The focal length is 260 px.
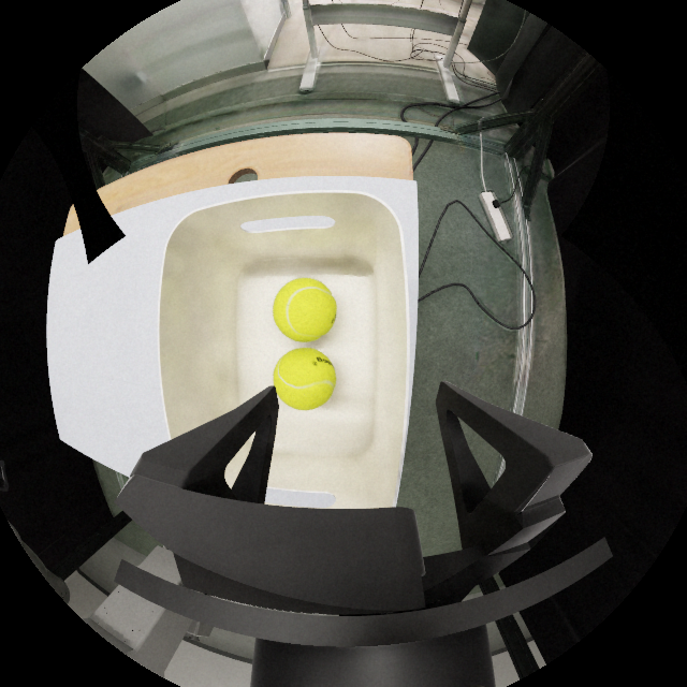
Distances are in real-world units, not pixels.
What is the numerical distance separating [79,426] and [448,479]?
126.1 cm

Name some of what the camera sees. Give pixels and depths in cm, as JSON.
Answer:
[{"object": "white power strip", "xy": [498, 230], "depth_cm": 86.1}]

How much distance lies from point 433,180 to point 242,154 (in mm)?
858

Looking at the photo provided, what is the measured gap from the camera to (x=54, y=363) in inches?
13.29

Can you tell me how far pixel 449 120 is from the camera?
0.857 metres

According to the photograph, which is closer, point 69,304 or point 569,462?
point 569,462

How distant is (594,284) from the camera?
0.674 m

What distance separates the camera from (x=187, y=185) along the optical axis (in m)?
0.323

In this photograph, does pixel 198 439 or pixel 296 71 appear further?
pixel 296 71

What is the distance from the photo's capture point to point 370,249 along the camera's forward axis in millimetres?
244

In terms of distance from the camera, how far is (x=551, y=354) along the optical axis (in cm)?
90.8

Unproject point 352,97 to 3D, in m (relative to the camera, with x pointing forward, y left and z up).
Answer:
(0.867, -0.044, 1.189)

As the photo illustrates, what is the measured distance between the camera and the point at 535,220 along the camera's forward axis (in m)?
0.874

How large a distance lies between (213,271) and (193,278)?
34 mm

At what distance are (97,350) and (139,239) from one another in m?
0.215

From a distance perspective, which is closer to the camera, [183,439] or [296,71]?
[183,439]

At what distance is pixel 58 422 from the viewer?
0.348m

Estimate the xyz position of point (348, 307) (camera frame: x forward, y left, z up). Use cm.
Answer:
(29.8, -0.6, 4.1)
